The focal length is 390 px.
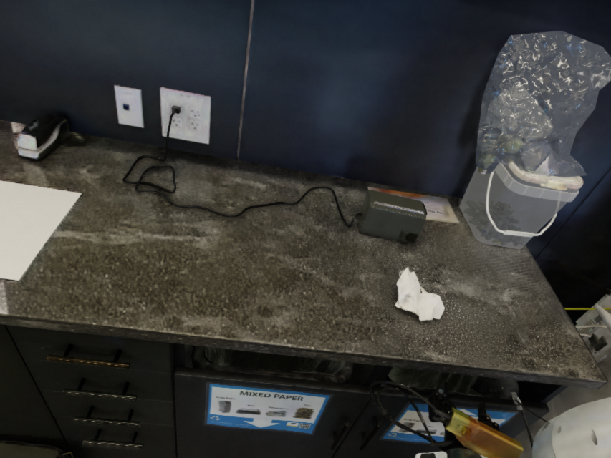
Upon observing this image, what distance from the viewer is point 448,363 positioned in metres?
0.810

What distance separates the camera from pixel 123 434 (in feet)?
3.587

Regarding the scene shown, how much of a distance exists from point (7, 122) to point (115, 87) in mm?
357

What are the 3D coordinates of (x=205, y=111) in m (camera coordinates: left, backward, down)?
(0.281, -1.109, -0.331)

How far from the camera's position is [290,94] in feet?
3.543

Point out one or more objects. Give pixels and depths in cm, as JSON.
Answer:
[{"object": "wall outlet", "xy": [184, 129], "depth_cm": 114.6}, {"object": "crumpled white paper", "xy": [426, 310], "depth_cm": 87.4}, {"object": "clear plastic bag", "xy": [531, 85], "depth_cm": 96.3}, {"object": "drawer", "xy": [104, 382], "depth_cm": 89.9}]

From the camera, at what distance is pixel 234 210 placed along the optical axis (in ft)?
3.408

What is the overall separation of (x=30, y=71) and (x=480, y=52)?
117.2 cm

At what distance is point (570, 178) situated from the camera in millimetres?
999

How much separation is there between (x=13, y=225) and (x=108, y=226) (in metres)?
0.185

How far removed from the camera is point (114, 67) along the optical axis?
1035mm

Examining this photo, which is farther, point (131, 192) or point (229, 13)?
point (131, 192)

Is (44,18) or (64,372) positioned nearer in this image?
(64,372)

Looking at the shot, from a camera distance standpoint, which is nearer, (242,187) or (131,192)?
(131,192)

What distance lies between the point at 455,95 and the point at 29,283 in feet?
3.610

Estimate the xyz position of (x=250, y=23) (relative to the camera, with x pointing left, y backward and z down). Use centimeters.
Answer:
(13.7, -98.0, -51.0)

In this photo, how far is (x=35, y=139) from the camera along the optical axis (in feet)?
3.282

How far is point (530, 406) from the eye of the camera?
0.978 m
